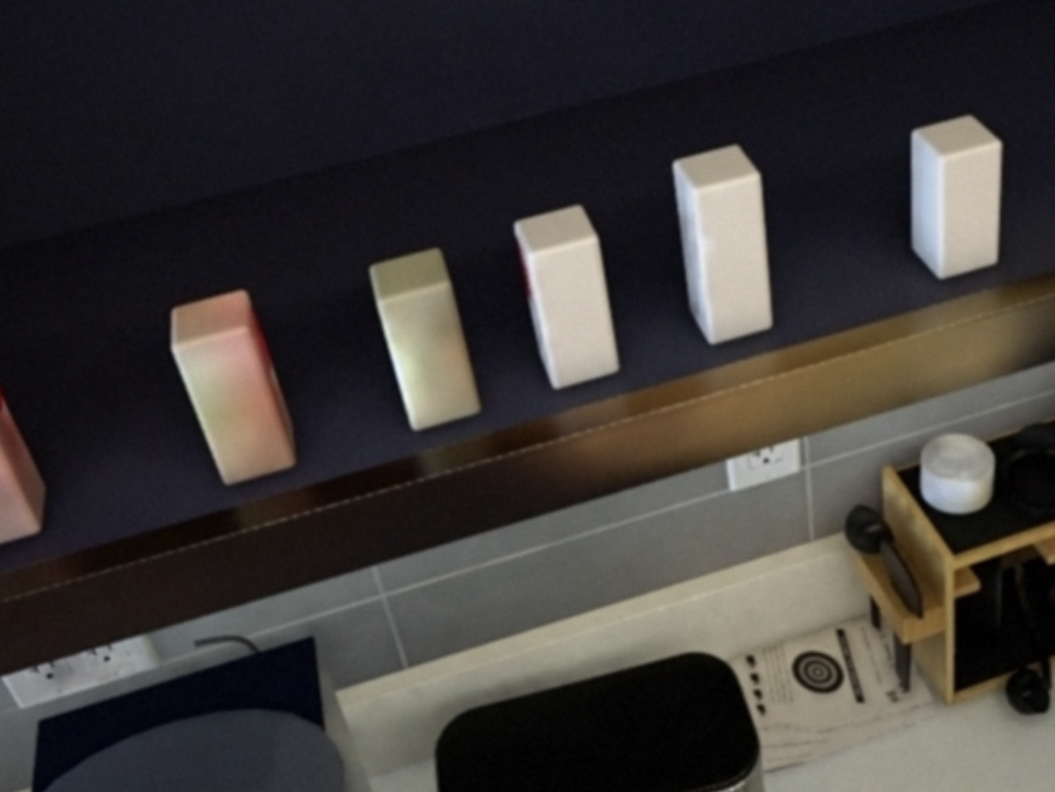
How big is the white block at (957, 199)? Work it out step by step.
True size ≈ 8.5 cm
Endpoints: (957, 118), (957, 274)
Size in pixels = 274 - 118 = 156 px
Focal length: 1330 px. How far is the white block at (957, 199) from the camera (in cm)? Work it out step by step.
Depth = focal length × true size / size in pixels = 1330 × 8.5 / 156 = 72.5 cm
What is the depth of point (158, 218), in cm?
88.5
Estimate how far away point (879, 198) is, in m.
0.80
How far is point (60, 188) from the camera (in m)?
0.87
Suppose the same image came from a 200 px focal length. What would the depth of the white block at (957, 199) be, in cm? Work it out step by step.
Depth = focal length × true size / size in pixels = 200 × 8.5 / 156 = 10.9 cm
